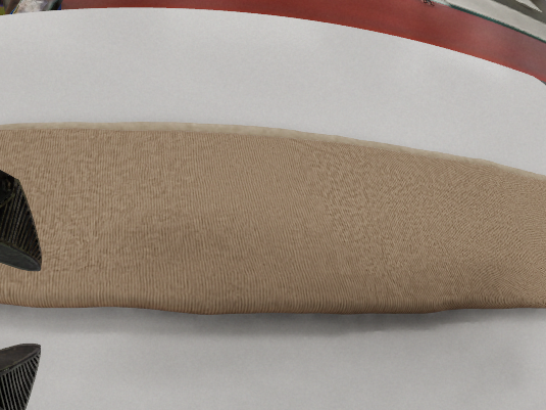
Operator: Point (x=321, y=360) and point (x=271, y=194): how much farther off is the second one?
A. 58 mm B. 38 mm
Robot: A. 58 mm
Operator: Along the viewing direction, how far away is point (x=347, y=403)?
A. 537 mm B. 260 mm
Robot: B. 260 mm
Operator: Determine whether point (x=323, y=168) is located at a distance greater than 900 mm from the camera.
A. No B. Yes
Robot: A. No
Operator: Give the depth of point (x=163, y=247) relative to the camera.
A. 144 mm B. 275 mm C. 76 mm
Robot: B. 275 mm
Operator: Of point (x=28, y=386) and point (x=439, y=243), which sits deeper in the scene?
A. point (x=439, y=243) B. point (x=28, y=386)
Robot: A. point (x=439, y=243)
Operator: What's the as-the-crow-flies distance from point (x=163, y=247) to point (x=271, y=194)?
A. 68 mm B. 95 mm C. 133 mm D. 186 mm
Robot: B. 95 mm
